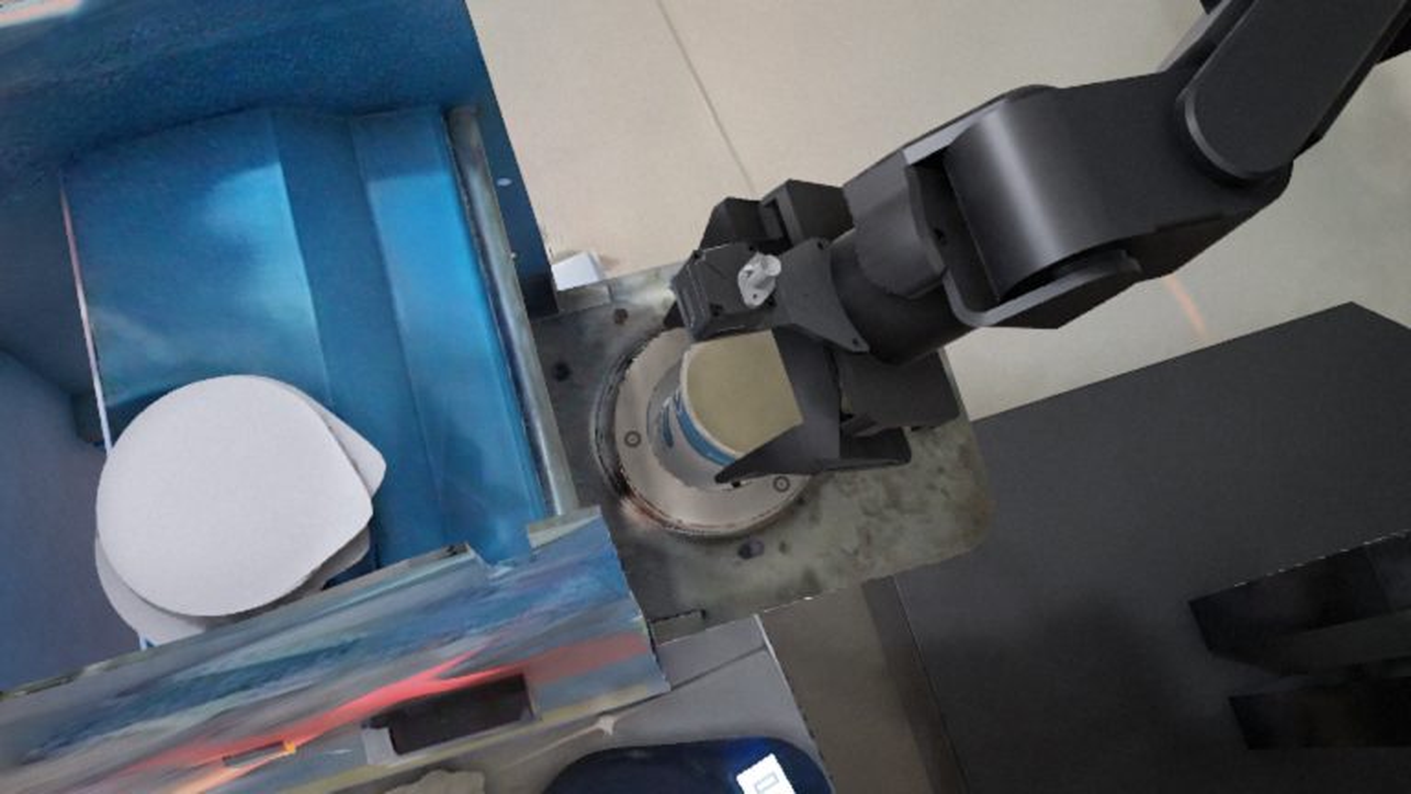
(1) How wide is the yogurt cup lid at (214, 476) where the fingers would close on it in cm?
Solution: 7.5cm
